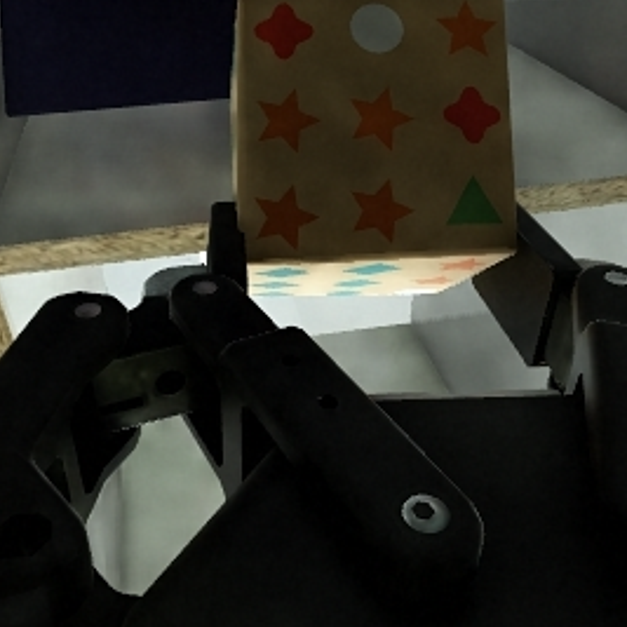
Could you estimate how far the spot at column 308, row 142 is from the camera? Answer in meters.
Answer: approximately 0.138 metres
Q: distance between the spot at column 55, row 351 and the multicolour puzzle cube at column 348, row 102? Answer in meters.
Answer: approximately 0.080 metres
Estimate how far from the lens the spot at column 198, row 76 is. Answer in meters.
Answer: approximately 0.284 metres
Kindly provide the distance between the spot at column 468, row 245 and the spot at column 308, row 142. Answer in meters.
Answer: approximately 0.038 metres
